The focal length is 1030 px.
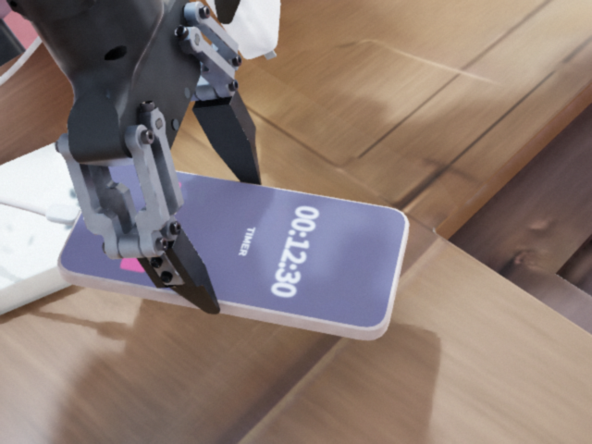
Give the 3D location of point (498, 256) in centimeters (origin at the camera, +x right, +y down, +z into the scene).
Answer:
(12.4, 2.1, 63.1)

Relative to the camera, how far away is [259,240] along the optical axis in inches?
19.40

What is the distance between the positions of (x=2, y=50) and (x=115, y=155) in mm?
653

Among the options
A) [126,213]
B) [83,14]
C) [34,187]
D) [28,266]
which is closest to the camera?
[83,14]

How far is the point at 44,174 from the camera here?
60.7 cm

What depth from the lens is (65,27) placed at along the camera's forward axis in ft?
1.247

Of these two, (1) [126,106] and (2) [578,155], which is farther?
(2) [578,155]

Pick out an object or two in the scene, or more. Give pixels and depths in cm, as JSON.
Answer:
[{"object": "white cable plug", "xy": [65, 217], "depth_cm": 50.6}, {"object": "white charging cable", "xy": [13, 67], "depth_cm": 63.9}]

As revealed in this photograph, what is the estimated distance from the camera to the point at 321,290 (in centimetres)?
47.3

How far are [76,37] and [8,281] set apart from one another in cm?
21.5

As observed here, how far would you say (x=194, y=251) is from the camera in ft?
1.450

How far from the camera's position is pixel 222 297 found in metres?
0.471

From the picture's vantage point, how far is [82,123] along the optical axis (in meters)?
0.396

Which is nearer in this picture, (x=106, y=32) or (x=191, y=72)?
(x=106, y=32)

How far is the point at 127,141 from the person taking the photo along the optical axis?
392 mm

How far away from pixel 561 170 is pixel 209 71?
304mm

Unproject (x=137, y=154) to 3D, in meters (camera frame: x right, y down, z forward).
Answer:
(-0.061, -0.026, 0.395)

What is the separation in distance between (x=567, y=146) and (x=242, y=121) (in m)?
0.287
